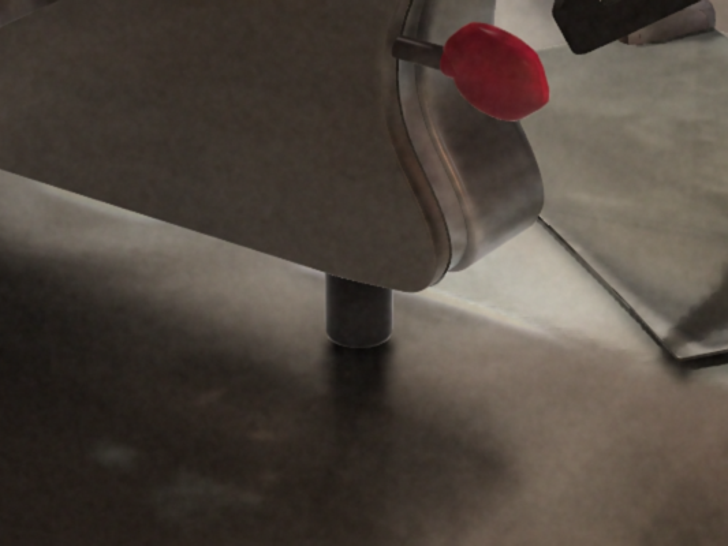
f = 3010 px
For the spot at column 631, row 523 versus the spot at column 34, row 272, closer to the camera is the spot at column 631, row 523.
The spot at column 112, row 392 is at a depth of 77 centimeters.
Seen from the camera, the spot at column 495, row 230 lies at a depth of 76 centimeters.
